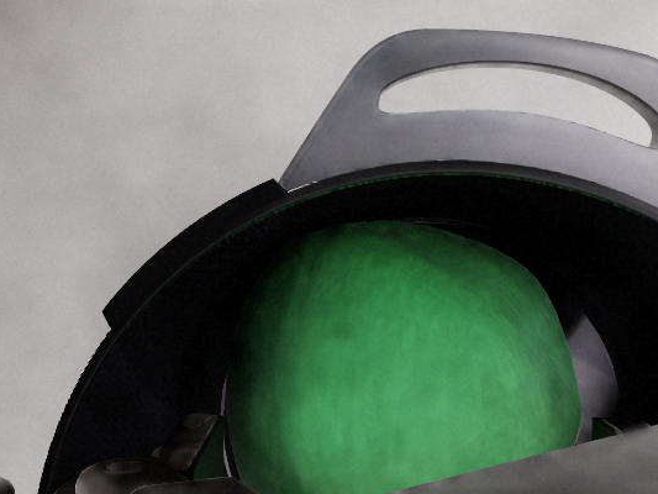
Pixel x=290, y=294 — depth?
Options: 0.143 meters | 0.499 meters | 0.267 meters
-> 0.143 meters
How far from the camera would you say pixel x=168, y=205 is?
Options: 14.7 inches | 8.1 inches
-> 8.1 inches
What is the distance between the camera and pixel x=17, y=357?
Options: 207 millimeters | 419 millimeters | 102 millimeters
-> 207 millimeters
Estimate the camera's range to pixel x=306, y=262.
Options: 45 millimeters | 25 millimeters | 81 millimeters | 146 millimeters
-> 146 millimeters
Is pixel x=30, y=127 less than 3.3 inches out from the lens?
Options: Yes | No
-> No
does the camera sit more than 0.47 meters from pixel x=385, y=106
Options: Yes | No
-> No
